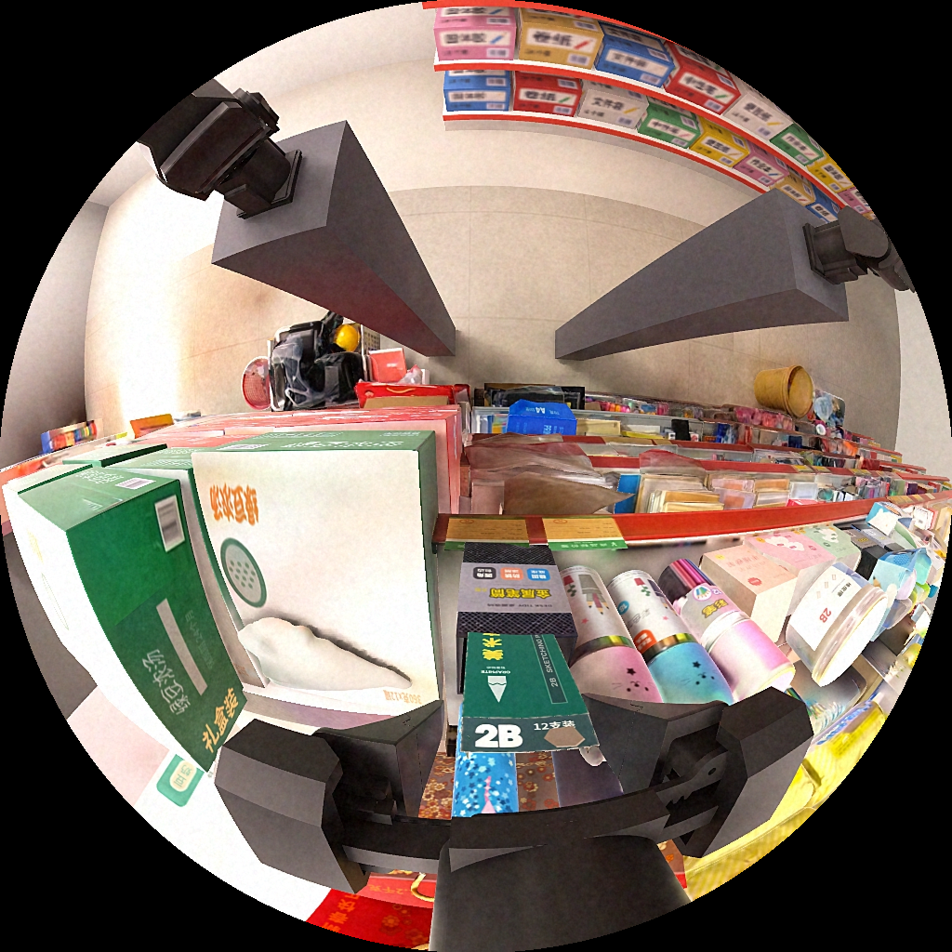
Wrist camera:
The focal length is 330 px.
sideways alignment to the green white carton at <153, 613> - left: 28.6 cm
fingertips to the price tag at <596, 535> - 17.7 cm
fingertip move to the surface at <279, 558> - left: 17.5 cm, up: 5.9 cm, forward: 8.2 cm
lateral gap from the fingertips to the surface at <138, 505> - left: 28.0 cm
finger alignment to the surface at <167, 485> - left: 28.1 cm, up: 11.2 cm
remaining stroke from the gripper tips to the green white carton at <153, 613> - 2.6 cm
remaining stroke from the gripper tips to the surface at <167, 485> - 4.4 cm
gripper advance to level with the surface at <138, 505> - 1.0 cm
